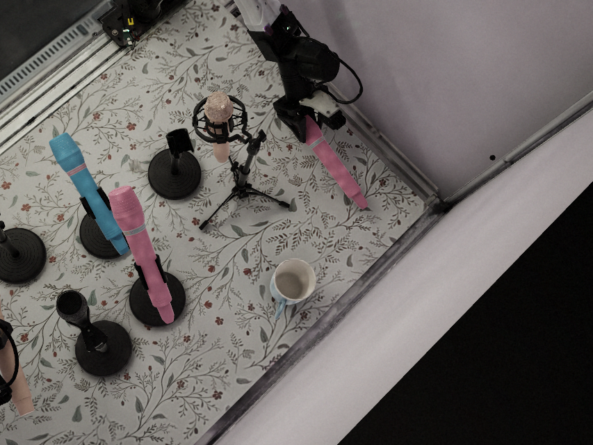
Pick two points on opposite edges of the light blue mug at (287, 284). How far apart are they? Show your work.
True size ~ 7.7 cm
Edges: (276, 269), (299, 301)
Size in the image = sqrt((299 - 276)**2 + (301 - 269)**2) = 39 px
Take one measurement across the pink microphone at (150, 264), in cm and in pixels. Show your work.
True size ~ 23.1 cm
Edges: (117, 187), (173, 315)
Size in the image = sqrt((173 - 117)**2 + (315 - 187)**2) = 140 px
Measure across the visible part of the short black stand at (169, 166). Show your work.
True size ~ 10.8 cm
Edges: (147, 175), (195, 158)
Size in the image = sqrt((195 - 147)**2 + (175 - 158)**2) = 51 px
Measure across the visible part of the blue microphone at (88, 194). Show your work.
True size ~ 23.0 cm
Edges: (58, 135), (118, 252)
Size in the image = sqrt((118 - 58)**2 + (252 - 135)**2) = 131 px
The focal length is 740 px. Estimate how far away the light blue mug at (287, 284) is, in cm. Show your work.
Depth = focal length * true size / size in the image = 740 * 7.7 / 39 = 146.1 cm
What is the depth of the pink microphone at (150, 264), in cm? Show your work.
Depth = focal length * true size / size in the image = 740 * 23.1 / 140 = 122.1 cm
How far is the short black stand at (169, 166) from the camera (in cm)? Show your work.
Depth = focal length * true size / size in the image = 740 * 10.8 / 51 = 156.7 cm
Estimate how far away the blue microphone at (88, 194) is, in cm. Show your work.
Depth = focal length * true size / size in the image = 740 * 23.0 / 131 = 129.9 cm
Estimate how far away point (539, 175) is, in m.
0.96
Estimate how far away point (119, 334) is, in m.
1.46
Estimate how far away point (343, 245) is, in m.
1.57
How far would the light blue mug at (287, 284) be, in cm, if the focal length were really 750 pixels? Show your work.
Depth = focal length * true size / size in the image = 750 * 7.7 / 39 = 148.1 cm
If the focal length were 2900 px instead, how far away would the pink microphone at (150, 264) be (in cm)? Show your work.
Depth = focal length * true size / size in the image = 2900 * 23.1 / 140 = 478.5 cm
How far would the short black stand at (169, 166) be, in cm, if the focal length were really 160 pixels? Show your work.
Depth = focal length * true size / size in the image = 160 * 10.8 / 51 = 33.9 cm
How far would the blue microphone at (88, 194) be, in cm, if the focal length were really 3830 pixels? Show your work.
Depth = focal length * true size / size in the image = 3830 * 23.0 / 131 = 672.4 cm
